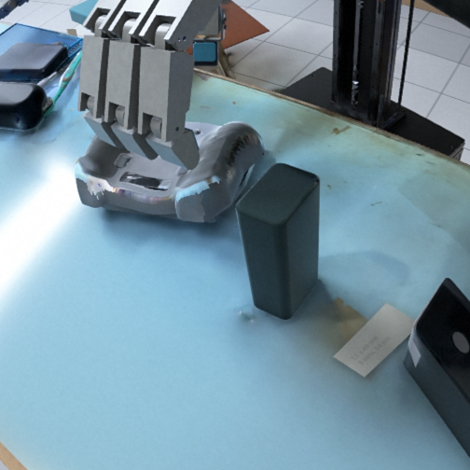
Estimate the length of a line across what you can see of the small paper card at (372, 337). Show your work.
Physical size ≈ 3.0 cm
Edge pixels: (362, 327), (389, 354)
Size in the image = √((389 - 362)² + (354 - 327)²) = 38 px
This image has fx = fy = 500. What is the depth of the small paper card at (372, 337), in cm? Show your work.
Distance = focal length · physical size / size in the image = 500 · 3.0 / 38 = 39.5 cm
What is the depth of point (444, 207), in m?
0.450
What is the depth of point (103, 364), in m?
0.366
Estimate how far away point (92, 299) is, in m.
0.403
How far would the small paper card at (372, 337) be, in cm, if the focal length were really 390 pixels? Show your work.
Distance = focal length · physical size / size in the image = 390 · 3.0 / 38 = 30.8 cm
